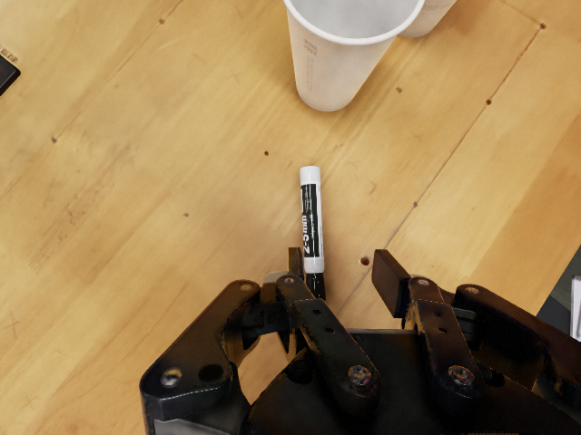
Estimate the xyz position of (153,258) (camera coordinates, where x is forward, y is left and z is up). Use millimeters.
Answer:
(258, 122, -37)

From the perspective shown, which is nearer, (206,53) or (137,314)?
(137,314)

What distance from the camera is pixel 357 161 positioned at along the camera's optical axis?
27.2cm

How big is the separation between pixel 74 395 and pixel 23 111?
26.1 cm

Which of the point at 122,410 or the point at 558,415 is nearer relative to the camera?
the point at 558,415

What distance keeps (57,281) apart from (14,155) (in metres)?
0.12

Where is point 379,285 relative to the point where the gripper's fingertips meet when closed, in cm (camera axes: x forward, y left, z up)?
(-1.5, -2.2, -1.2)

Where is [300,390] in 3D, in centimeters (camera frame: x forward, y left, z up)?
(7.7, -0.3, -4.6)

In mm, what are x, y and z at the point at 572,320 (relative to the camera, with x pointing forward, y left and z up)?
(374, -363, -133)

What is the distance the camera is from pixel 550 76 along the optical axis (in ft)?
0.94

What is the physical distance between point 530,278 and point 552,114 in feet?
0.53

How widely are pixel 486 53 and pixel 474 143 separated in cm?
9.6

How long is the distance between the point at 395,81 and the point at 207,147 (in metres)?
0.19

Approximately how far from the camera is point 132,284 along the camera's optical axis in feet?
0.84

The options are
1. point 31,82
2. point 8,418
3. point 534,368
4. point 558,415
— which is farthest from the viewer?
point 31,82

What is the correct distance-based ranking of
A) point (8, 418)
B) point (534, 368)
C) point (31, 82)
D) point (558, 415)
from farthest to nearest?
point (31, 82)
point (8, 418)
point (534, 368)
point (558, 415)

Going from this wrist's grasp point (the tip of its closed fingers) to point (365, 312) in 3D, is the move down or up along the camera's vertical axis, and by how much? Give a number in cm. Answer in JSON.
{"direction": "down", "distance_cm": 5.8}

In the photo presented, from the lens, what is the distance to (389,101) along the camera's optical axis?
11.02 inches

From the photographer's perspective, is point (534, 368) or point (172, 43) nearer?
point (534, 368)

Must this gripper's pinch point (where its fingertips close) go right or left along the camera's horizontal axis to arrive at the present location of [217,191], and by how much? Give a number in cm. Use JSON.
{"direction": "left", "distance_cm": 9.4}

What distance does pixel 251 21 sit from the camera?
0.943 feet

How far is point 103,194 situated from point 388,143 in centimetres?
26.8

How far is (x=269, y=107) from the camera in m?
0.28

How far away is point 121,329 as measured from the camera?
0.25 meters

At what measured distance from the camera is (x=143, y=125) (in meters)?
0.27

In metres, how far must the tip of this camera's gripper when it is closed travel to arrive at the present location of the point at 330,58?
0.13

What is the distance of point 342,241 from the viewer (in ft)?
0.86
